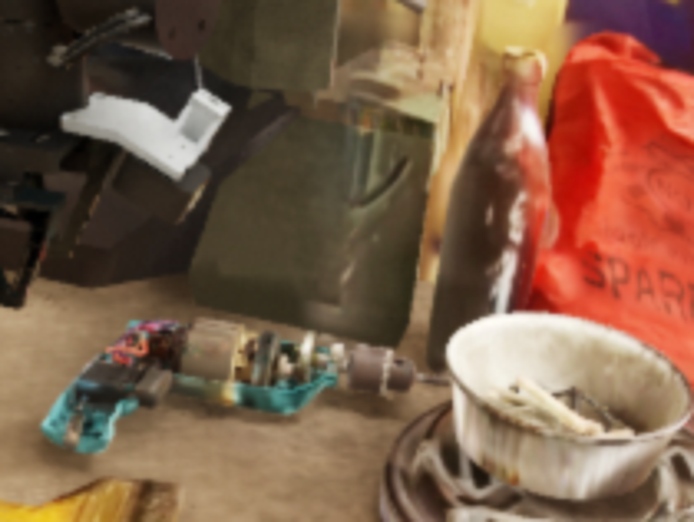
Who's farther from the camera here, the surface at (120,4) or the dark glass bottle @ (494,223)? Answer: the dark glass bottle @ (494,223)
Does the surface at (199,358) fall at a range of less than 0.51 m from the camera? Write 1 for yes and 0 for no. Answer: 0
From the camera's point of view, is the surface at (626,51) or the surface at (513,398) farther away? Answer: the surface at (626,51)
